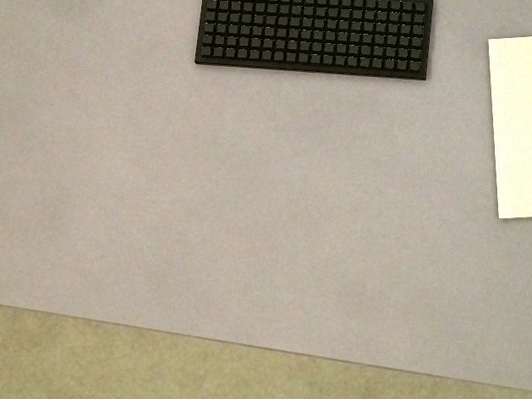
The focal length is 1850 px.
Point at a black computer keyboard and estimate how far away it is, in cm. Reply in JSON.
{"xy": [380, 19], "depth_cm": 284.7}
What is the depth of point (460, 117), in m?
2.818
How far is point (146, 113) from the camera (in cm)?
287.1
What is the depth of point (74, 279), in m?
2.819
